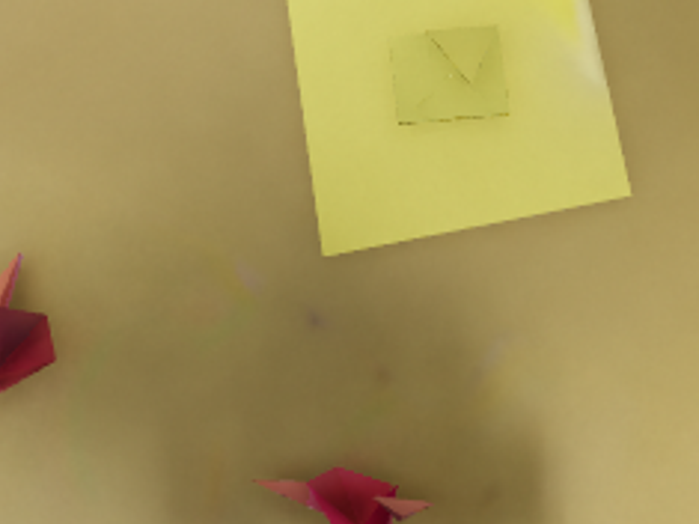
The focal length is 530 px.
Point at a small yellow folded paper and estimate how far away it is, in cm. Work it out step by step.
Position in the image: (450, 69)
Endpoints: (393, 79), (501, 70)
Apparent span = sqrt((501 - 393)^2 + (79 - 70)^2) = 108 px
Real span: about 3.6 cm
Depth = focal length * real span / apparent span = 530 * 3.6 / 108 = 17.7 cm
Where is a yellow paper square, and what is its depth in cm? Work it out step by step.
Position in the image: (542, 37)
Endpoints: (303, 111), (600, 52)
Apparent span = sqrt((600 - 303)^2 + (111 - 52)^2) = 303 px
Real span: about 10.0 cm
Depth = focal length * real span / apparent span = 530 * 10.0 / 303 = 17.5 cm
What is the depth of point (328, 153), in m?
0.172
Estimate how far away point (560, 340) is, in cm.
16.6
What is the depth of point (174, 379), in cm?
16.4
